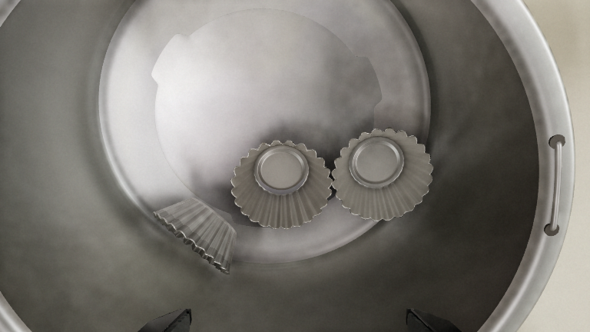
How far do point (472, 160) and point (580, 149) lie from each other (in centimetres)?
10.2

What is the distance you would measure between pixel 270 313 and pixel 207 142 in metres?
0.099

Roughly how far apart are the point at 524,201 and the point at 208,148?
0.542 feet

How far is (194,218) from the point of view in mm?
268

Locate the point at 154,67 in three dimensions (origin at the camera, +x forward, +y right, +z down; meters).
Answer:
(0.271, -0.073, -0.052)

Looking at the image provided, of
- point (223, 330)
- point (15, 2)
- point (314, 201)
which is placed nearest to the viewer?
point (15, 2)

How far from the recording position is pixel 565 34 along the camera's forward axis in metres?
0.269

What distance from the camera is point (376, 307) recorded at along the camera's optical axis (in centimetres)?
25.6

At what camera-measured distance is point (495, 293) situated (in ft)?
0.647

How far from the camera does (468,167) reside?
23.7 cm

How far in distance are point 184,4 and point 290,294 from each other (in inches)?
6.50

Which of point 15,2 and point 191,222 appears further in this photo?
point 191,222

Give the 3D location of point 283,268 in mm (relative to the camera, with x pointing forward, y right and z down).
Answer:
(313, -7, 62)

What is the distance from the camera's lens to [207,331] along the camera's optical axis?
0.260 metres

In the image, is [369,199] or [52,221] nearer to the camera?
[52,221]

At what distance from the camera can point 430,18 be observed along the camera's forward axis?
8.73 inches

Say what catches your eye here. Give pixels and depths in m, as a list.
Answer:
- silver fluted mold (366, 174): 0.293 m

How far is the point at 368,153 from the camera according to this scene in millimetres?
288
